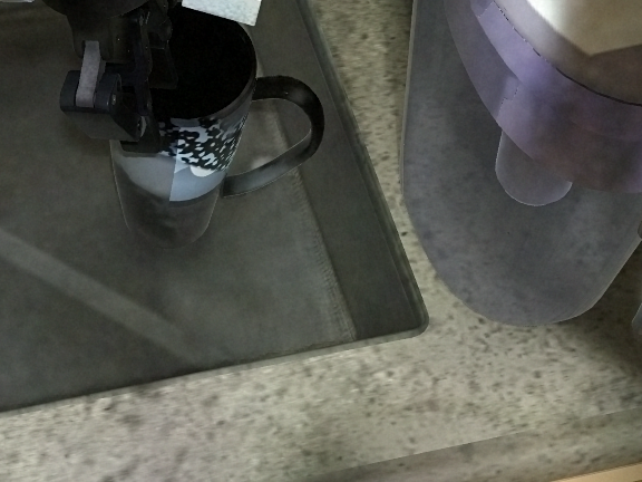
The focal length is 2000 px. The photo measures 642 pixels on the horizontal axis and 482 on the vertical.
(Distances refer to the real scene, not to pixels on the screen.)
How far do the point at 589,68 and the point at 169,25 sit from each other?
30.6 cm

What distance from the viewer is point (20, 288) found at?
49.10 inches

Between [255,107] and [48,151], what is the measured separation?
0.143m

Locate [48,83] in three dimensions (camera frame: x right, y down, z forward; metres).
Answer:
(-0.183, -0.106, 1.339)

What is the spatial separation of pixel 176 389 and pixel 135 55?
175mm

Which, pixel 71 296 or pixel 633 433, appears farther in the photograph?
pixel 71 296

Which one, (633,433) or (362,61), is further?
(362,61)

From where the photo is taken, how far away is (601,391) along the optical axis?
3.496 ft

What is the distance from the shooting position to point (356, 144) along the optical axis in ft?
3.795

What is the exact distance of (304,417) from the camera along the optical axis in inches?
40.84

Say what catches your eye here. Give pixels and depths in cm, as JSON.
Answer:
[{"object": "translucent plastic container", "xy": [562, 128], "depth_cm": 89.6}]

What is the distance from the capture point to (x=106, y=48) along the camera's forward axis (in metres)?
0.998

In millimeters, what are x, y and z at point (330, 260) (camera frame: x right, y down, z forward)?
(6, 12, 1270)

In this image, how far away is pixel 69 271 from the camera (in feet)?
4.125

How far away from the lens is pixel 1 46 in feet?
4.435

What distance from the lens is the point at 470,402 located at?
1.053 meters

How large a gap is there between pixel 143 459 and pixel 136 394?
38 mm

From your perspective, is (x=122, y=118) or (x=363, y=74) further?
(x=363, y=74)
